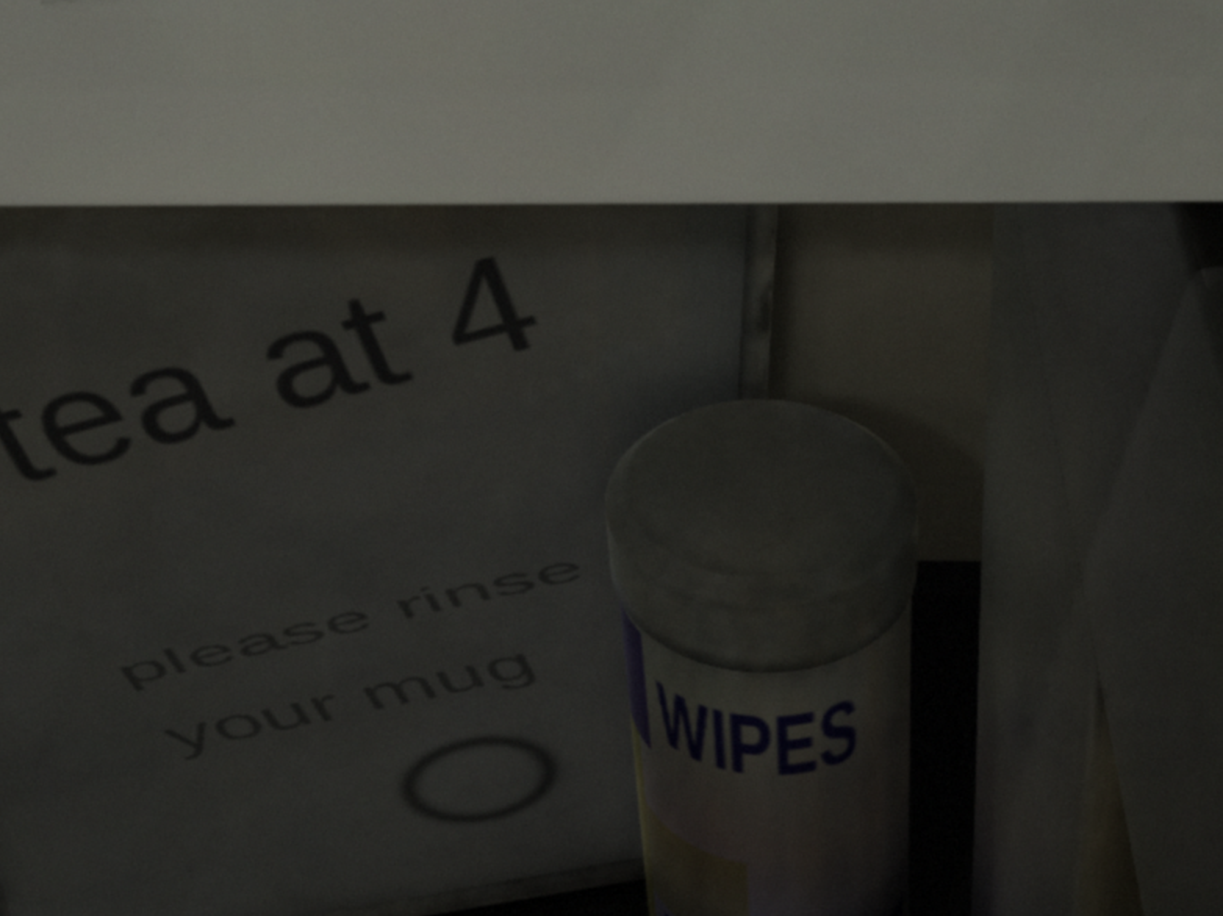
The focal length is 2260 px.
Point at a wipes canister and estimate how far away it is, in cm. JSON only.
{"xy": [735, 816], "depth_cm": 60.9}
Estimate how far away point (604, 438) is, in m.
0.645
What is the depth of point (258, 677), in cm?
67.2
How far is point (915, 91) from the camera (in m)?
0.242
